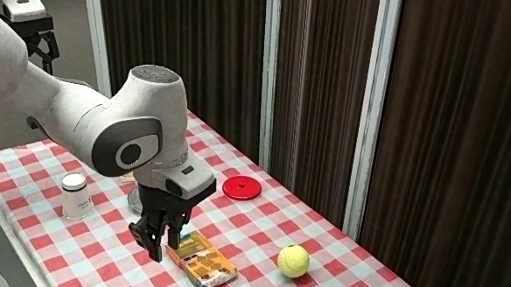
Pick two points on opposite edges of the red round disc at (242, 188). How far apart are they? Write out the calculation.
Actual span ≈ 9.5 cm
Endpoints: (222, 188), (261, 188)
Span in pixels = 261 - 222 = 39 px
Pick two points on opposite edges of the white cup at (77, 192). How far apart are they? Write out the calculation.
Actual span ≈ 10.6 cm
Endpoints: (77, 172), (77, 219)
Span in pixels = 219 - 172 = 47 px
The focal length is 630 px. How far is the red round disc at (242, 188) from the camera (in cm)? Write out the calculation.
Distance from the camera = focal length * actual span / span in pixels = 630 * 9.5 / 39 = 153.5 cm
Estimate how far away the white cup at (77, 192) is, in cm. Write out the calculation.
Distance from the camera = focal length * actual span / span in pixels = 630 * 10.6 / 47 = 142.1 cm
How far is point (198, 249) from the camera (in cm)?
133.4
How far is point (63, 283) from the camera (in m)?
1.26
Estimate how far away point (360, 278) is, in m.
1.32
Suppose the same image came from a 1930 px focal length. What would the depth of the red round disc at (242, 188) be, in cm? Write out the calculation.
Distance from the camera = focal length * actual span / span in pixels = 1930 * 9.5 / 39 = 470.1 cm
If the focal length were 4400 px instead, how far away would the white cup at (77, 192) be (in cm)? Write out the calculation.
Distance from the camera = focal length * actual span / span in pixels = 4400 * 10.6 / 47 = 992.3 cm
